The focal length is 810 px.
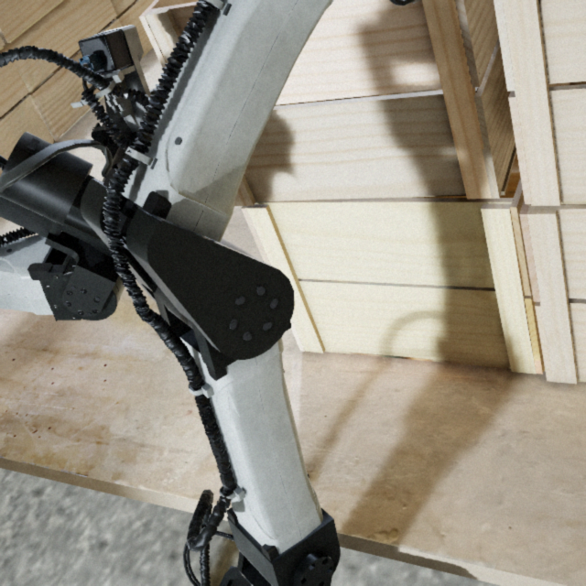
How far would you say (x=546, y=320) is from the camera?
809mm

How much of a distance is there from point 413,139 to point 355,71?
8.4 cm

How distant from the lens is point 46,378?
1.145 metres

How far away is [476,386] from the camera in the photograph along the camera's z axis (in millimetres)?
899

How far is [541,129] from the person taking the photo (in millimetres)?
674

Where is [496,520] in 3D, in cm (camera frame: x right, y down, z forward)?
(19.4, 21.7, 76.9)

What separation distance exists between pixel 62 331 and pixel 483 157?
74.1 centimetres

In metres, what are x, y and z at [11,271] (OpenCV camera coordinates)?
(-0.244, -0.019, 0.698)

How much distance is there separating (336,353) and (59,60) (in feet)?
1.713

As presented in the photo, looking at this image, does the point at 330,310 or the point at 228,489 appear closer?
the point at 228,489

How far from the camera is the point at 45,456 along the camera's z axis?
3.360 feet

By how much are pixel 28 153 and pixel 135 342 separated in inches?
21.46

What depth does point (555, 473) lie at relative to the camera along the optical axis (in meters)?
0.788

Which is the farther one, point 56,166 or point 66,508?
point 66,508

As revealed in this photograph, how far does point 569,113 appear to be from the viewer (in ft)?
2.171

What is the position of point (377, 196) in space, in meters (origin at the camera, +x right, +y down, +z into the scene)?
(0.085, -0.097, 0.811)

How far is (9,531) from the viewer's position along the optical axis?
206.0cm

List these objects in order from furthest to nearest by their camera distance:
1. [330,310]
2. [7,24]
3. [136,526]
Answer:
1. [136,526]
2. [7,24]
3. [330,310]

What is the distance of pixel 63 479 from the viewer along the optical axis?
1.011 metres

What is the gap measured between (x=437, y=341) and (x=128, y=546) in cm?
125.3

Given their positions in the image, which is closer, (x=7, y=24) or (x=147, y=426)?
(x=147, y=426)

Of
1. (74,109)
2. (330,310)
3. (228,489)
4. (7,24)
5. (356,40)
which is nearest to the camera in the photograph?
(228,489)

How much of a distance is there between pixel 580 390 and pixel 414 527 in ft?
0.767
